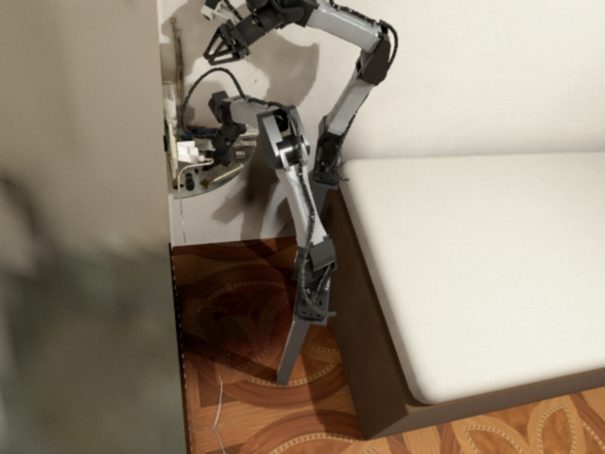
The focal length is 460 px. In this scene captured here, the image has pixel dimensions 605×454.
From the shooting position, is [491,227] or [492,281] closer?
[492,281]

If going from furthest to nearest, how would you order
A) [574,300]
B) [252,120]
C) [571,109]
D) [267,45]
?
[571,109] → [574,300] → [267,45] → [252,120]

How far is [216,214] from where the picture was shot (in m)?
1.910

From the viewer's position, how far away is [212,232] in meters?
2.011

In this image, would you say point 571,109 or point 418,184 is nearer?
point 418,184

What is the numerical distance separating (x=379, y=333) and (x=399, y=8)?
989mm

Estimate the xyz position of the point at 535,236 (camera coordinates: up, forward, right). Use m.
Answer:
(-0.037, 1.718, 0.869)

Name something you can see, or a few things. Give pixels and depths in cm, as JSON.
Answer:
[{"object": "wall socket", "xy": [174, 162], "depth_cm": 107.6}, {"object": "white charger plug", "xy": [191, 154], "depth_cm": 111.1}, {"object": "metal cylinder", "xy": [233, 171], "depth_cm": 137.9}]

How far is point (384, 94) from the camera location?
1.558m

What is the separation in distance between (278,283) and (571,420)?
1364 millimetres

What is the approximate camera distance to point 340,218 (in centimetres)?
176.8

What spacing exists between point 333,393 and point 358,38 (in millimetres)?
1305

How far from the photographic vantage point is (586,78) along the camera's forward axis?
1730mm

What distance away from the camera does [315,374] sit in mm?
1833

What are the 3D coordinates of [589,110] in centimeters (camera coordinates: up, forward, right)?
(48.1, 189.6, 118.1)

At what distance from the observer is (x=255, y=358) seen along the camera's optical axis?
5.971ft

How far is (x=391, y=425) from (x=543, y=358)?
51.7 centimetres

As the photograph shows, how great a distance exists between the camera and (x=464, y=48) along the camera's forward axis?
1.473m
